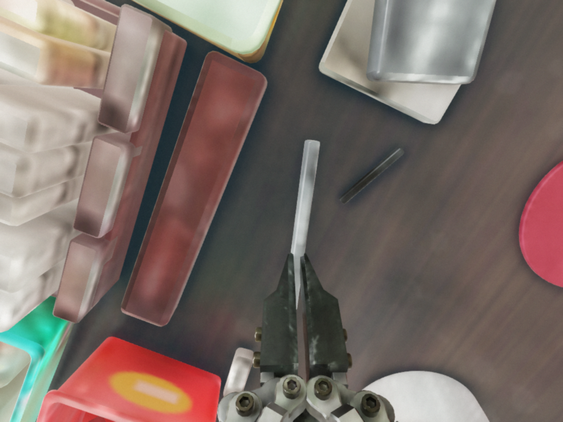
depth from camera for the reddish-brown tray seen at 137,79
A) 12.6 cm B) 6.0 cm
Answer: A) 12.6 cm
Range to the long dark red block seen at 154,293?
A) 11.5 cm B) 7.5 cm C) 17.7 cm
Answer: C) 17.7 cm
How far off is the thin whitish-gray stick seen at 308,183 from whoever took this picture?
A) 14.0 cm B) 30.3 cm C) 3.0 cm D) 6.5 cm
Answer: A) 14.0 cm
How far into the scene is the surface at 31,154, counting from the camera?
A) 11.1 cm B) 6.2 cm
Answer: A) 11.1 cm
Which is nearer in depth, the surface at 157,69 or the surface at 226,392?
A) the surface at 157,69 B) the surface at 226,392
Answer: A) the surface at 157,69
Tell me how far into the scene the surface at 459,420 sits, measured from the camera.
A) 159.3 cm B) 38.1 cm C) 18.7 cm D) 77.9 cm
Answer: C) 18.7 cm
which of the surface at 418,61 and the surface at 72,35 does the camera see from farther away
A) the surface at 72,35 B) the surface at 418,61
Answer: B) the surface at 418,61
